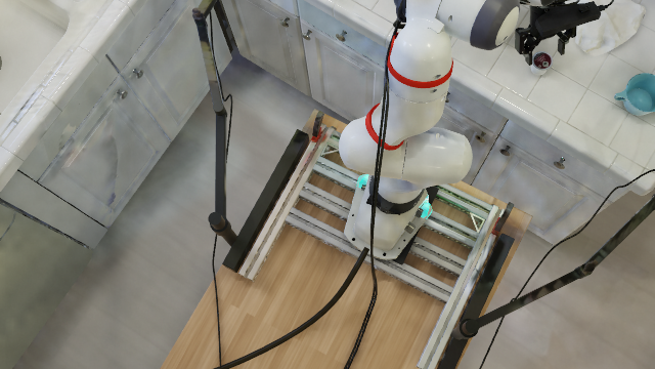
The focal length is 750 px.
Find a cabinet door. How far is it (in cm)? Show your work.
Position in the image: (119, 116)
Opposite edges: (72, 205), (145, 108)
Span in the image = sqrt((145 - 72)^2 + (205 - 108)^2) = 121 px
Actual span: about 37.3 cm
Depth = focal length * actual span / span in the image = 750 * 37.3 / 121 = 231.2 cm
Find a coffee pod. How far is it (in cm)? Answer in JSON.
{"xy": [540, 63], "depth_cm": 180.7}
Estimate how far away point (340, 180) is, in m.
1.80
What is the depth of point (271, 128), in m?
2.83
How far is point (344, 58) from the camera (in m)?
2.21
